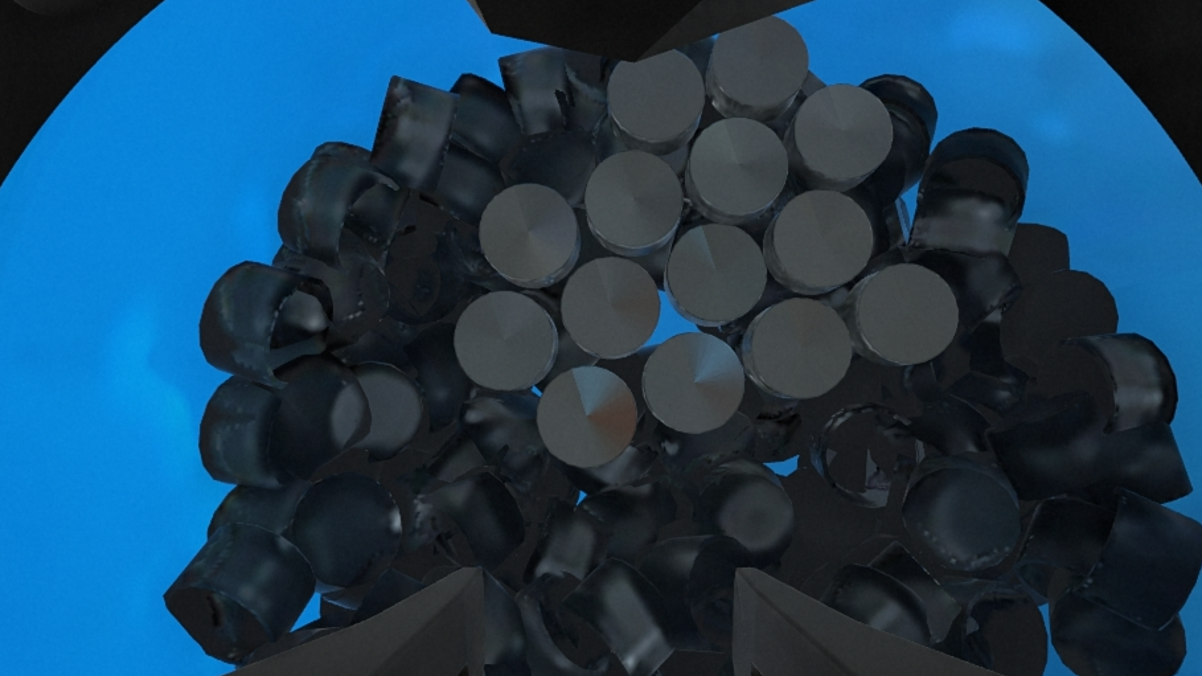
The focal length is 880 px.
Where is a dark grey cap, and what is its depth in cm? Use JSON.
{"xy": [720, 285], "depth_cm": 24.5}
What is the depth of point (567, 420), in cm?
24.3
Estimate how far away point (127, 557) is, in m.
0.213
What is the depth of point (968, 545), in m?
0.240
